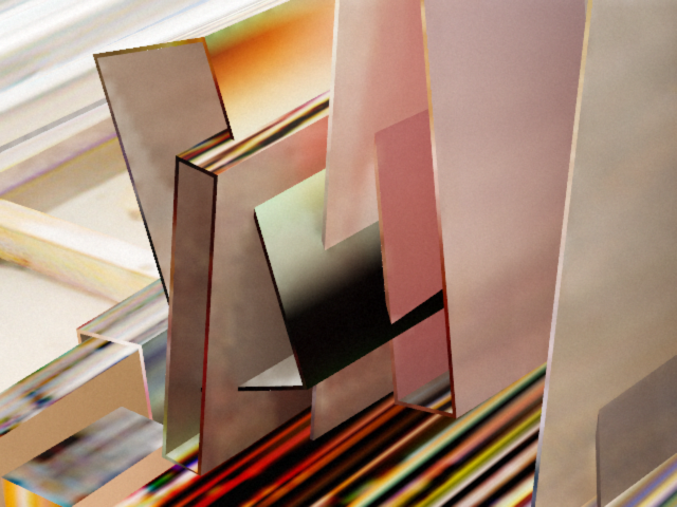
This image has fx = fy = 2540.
I'm trying to tell which is farther from the camera, pixel (148, 72) or pixel (110, 277). Use a full sentence. Comparing how far pixel (148, 72) and pixel (110, 277) are from the camera, the farther is pixel (110, 277).
I'm trying to tell which is farther from the camera, pixel (613, 92) or pixel (523, 357). Use a full sentence. Comparing how far pixel (613, 92) and pixel (523, 357) are from the camera, the farther is pixel (523, 357).
How far is pixel (523, 357) from pixel (613, 92)? Tell me briefly. Between pixel (523, 357) and pixel (613, 92), the distance is 5.5 inches.
Give me the range from the camera to pixel (512, 248). Tell me briefly. Judging by eye, pixel (512, 248) is 32.1 inches from the camera.
What depth would a depth sensor at the camera report for pixel (328, 386)? Use a full sentence. The estimated depth of pixel (328, 386) from the camera is 32.3 inches.
Please report the distance between the lens and pixel (371, 72). Use a full sentence. In this image, the depth of pixel (371, 72) is roughly 30.5 inches.
